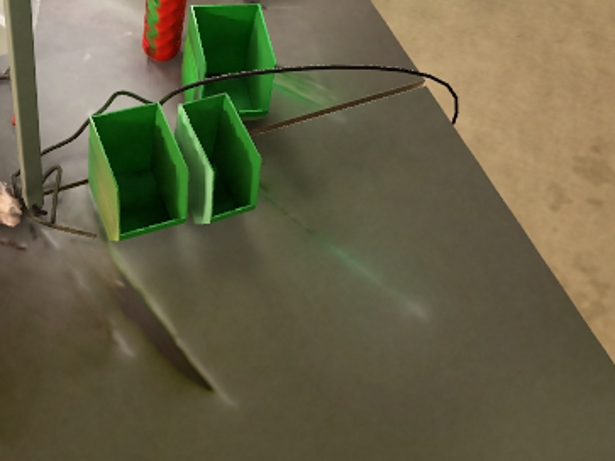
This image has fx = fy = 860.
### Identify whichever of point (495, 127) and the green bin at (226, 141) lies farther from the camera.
point (495, 127)

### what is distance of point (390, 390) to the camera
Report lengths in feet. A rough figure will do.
5

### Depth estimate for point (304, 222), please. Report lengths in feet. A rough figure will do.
5

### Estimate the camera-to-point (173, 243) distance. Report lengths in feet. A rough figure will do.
5

